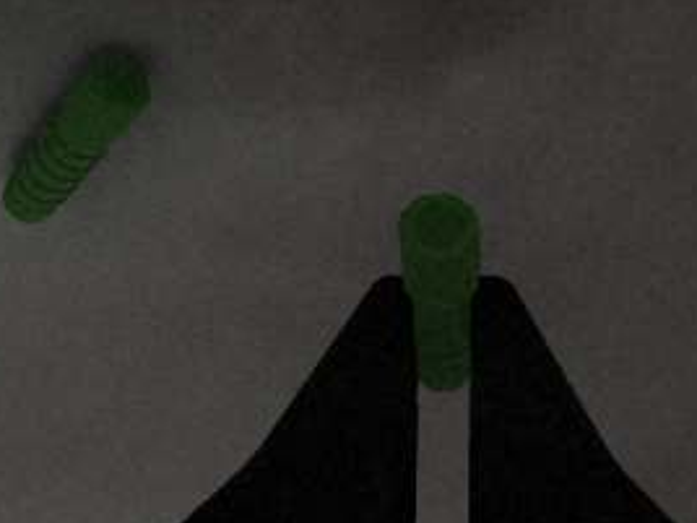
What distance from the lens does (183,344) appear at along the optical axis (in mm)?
177

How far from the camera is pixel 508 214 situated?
0.480 feet

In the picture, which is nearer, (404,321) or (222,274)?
(404,321)

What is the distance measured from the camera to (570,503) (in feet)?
0.24

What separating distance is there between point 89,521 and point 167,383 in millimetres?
59

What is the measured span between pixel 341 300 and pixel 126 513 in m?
0.09

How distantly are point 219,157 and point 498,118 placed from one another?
0.03 metres

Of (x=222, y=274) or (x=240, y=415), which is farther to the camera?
(x=240, y=415)

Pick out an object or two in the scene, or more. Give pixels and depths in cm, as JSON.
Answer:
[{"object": "green wall plug", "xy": [453, 269], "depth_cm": 9.7}]

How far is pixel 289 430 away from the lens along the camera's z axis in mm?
83

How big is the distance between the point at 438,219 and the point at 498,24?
2.7cm

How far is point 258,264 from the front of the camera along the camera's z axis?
0.518 ft

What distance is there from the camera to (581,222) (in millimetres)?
147

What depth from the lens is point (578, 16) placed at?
11.8cm

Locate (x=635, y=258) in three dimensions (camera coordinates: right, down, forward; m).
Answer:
(0.033, 0.000, 0.153)

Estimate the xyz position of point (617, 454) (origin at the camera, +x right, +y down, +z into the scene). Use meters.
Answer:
(0.041, 0.029, 0.202)

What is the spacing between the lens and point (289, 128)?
0.442ft

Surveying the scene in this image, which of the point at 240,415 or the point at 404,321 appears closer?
the point at 404,321
